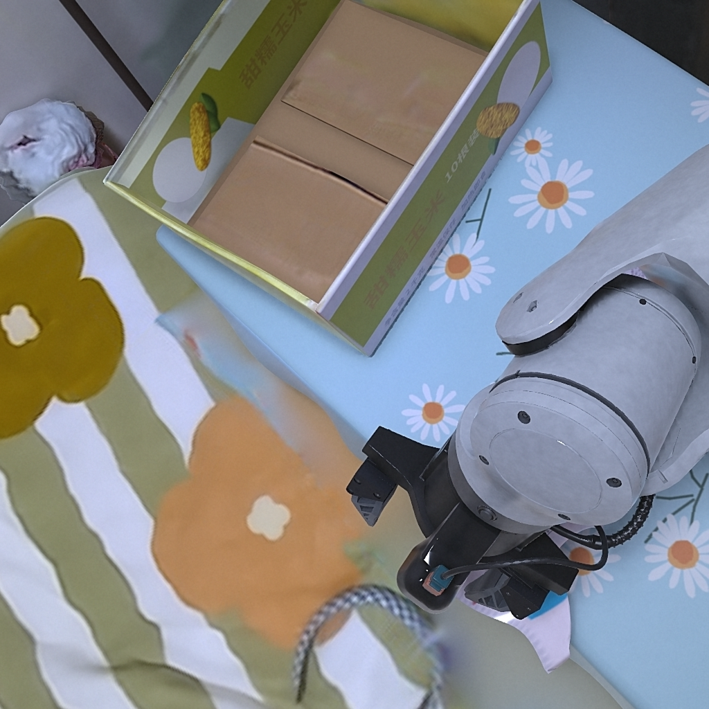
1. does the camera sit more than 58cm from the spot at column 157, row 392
Yes.
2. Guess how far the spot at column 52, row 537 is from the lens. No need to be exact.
102cm.
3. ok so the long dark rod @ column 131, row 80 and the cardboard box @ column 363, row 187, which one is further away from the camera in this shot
The long dark rod.
